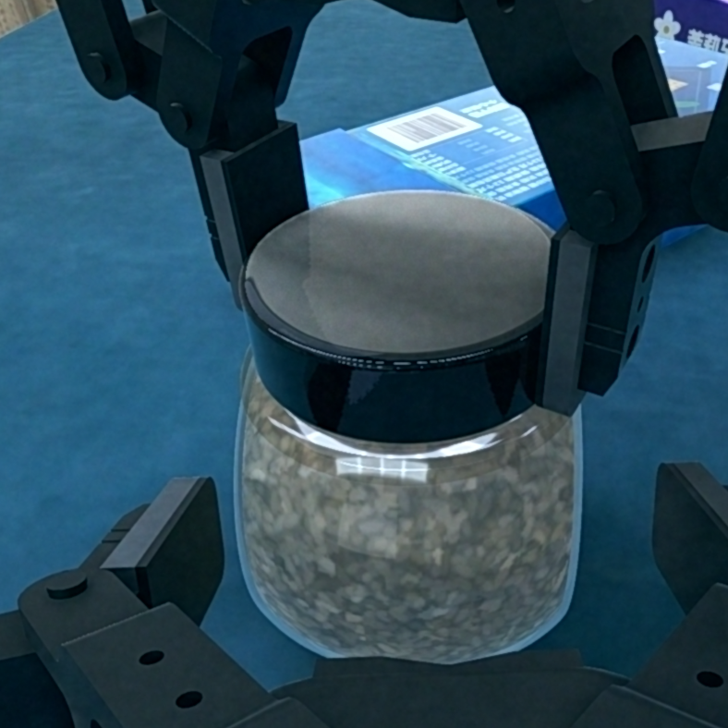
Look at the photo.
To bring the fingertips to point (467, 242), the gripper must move 1cm right, 5cm up and 2cm forward.
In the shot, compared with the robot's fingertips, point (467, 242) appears higher.
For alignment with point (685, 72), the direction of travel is right.
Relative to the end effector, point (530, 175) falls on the right.
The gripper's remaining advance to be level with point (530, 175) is 16cm.
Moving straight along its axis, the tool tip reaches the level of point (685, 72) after 26cm.
